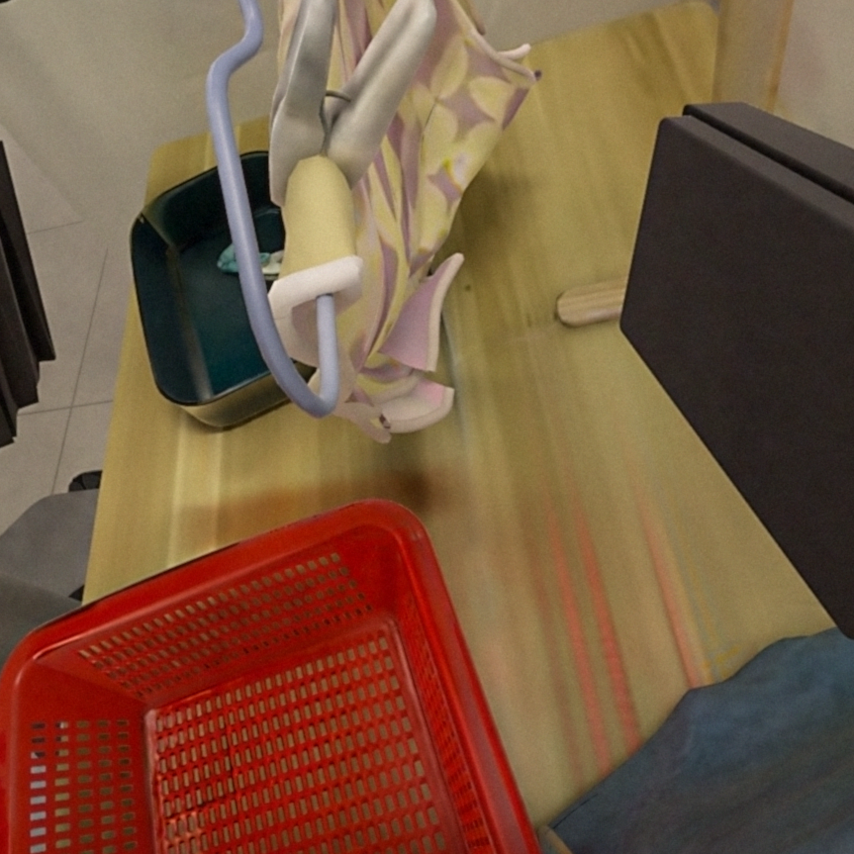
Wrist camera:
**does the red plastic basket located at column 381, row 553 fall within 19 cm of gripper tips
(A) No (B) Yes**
A

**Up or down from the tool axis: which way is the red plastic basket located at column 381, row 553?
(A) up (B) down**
B

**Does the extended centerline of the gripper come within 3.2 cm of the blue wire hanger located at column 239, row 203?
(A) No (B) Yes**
B

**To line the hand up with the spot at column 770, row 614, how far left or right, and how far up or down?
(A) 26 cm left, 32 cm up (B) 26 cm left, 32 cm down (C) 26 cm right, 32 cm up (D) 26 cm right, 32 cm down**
D

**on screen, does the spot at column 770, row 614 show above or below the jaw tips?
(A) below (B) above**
A

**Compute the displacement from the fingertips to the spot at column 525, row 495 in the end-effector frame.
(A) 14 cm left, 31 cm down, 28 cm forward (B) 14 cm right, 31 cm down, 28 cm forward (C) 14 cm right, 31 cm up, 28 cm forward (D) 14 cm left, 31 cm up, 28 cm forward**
B

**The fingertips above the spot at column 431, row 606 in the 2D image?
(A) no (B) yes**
B

